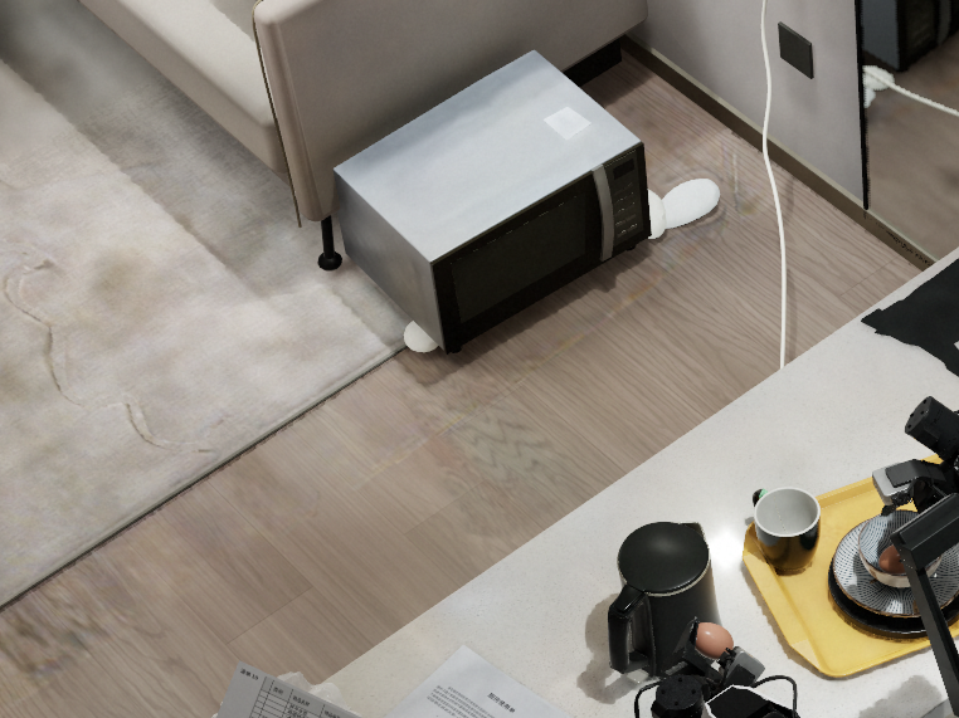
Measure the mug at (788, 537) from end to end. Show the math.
Physical size ≈ 11.5 cm
Opposite edges: (785, 486), (791, 570)
Size in pixels = √((791 - 785)² + (570 - 486)²) = 84 px
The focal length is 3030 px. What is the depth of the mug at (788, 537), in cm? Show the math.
Depth = focal length × physical size / size in pixels = 3030 × 11.5 / 84 = 414.8 cm
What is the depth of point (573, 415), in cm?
556.9
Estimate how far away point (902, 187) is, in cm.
559.6
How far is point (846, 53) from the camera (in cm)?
551.5
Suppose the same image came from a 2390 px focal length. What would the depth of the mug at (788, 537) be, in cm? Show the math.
Depth = focal length × physical size / size in pixels = 2390 × 11.5 / 84 = 327.2 cm
